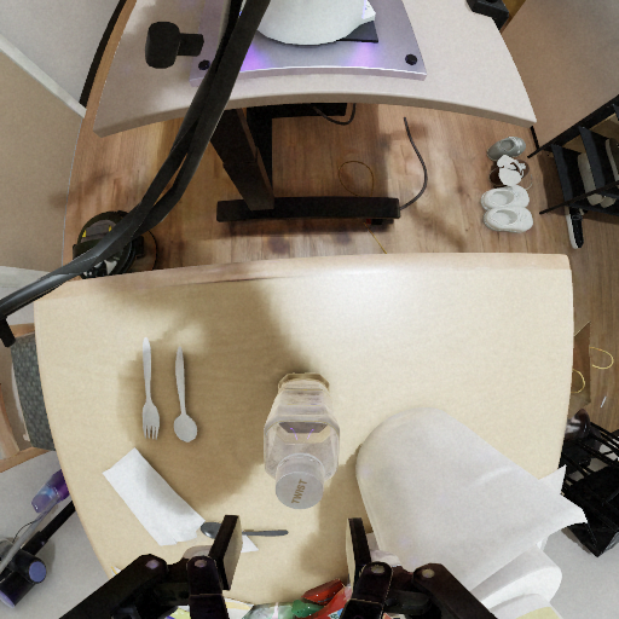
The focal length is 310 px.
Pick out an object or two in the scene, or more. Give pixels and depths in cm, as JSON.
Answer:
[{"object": "white paper napkin", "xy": [136, 481], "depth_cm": 38.3}, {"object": "white plastic fork", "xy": [149, 420], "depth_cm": 38.1}, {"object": "clear bottle", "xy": [293, 418], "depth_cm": 22.2}, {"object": "shoe rack", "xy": [603, 166], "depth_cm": 77.2}]

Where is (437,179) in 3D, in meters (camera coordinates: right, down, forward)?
(0.524, -0.534, 1.140)

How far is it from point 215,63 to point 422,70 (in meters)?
0.373

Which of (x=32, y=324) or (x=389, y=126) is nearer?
(x=32, y=324)

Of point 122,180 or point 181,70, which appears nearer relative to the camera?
point 181,70

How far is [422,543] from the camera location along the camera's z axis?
167mm

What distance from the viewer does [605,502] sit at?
517 millimetres

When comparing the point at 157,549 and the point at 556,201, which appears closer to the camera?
the point at 157,549

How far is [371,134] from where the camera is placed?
1.137 metres

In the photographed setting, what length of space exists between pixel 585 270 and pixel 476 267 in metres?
1.407

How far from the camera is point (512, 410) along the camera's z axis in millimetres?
386

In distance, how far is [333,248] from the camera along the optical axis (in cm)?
114.2

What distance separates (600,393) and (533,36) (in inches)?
74.21

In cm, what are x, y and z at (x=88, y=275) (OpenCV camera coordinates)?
(-75.6, -11.8, 88.5)

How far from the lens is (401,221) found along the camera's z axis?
3.746 ft

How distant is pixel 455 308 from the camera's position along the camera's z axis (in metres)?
0.384

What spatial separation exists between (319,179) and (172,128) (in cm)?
71.0

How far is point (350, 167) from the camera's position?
1138 mm
